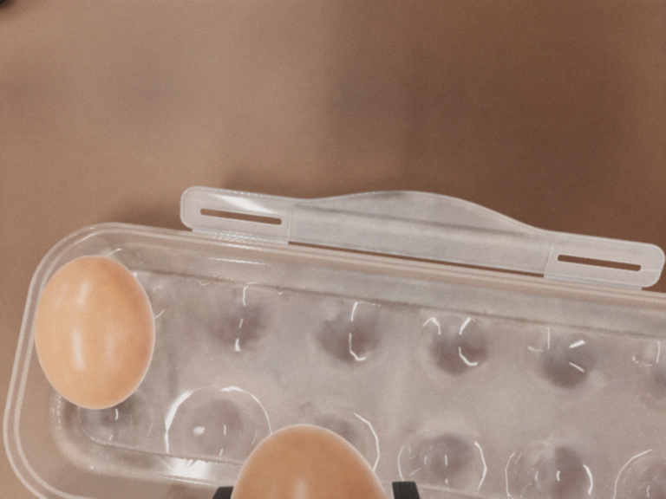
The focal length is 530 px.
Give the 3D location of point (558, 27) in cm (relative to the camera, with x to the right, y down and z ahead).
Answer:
(10.5, -10.4, 24.7)

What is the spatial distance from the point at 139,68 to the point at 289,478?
0.20 meters

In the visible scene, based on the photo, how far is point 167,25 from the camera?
0.813ft

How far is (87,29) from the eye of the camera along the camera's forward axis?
0.25 metres

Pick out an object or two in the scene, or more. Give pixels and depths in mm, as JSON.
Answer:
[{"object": "brown egg", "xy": [112, 340], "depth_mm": 192}]

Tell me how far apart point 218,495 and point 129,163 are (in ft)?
0.52

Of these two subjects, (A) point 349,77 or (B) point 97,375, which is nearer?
(B) point 97,375

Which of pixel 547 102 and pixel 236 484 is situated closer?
pixel 236 484

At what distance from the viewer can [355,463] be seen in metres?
0.13

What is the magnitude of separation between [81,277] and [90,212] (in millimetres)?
55

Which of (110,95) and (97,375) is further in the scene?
(110,95)

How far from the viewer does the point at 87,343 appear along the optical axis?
0.19 metres

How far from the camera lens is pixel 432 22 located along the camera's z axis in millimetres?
248

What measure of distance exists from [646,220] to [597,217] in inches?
0.86

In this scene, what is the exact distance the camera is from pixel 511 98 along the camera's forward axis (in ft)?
0.80

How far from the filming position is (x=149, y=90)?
0.24 metres

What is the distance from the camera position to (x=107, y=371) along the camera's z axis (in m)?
0.19

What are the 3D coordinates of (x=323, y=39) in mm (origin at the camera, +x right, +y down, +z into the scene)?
(-4, -98, 247)
